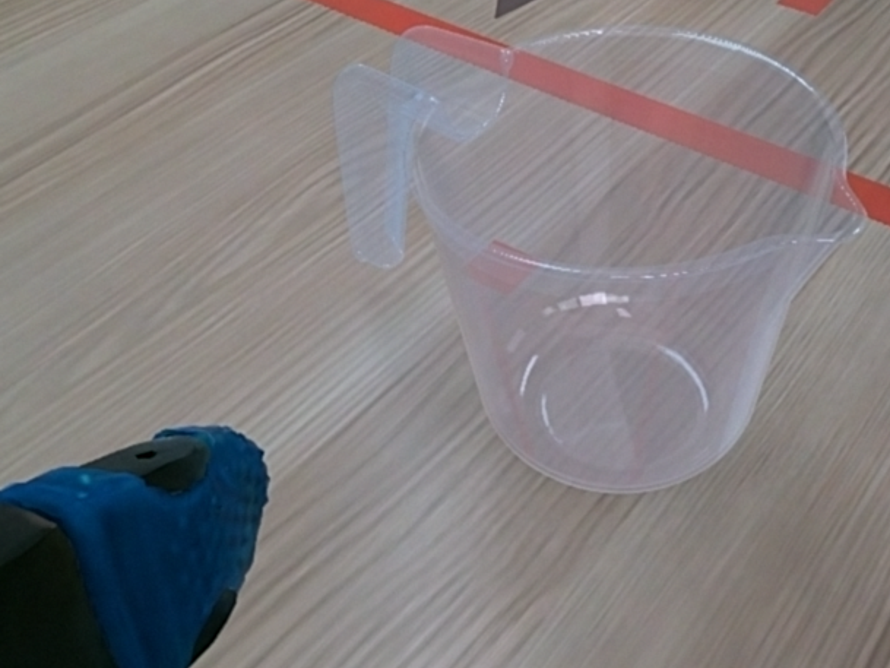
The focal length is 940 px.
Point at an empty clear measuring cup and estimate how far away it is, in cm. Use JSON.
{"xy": [617, 255], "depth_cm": 27.2}
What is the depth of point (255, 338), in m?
0.286
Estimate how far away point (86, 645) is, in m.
0.093
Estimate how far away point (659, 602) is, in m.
0.227
